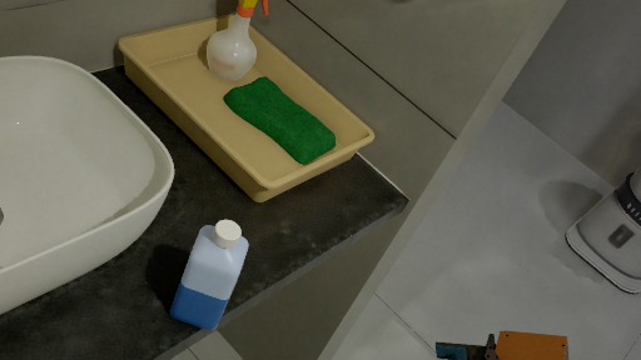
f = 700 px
Out of the white spray bottle at <229, 45> and the liquid soap container at <193, 304>, closest to the camera is the liquid soap container.
A string stretched from the liquid soap container at <193, 304> to the white spray bottle at <229, 45> would measure 0.58 m.
The camera's distance to the spot at pixel <281, 129> comes out to 1.26 m.
From the lens, the spot at pixel <389, 285> is about 2.21 m away.
The camera's distance to the white cap at <232, 233> comes out to 0.85 m.
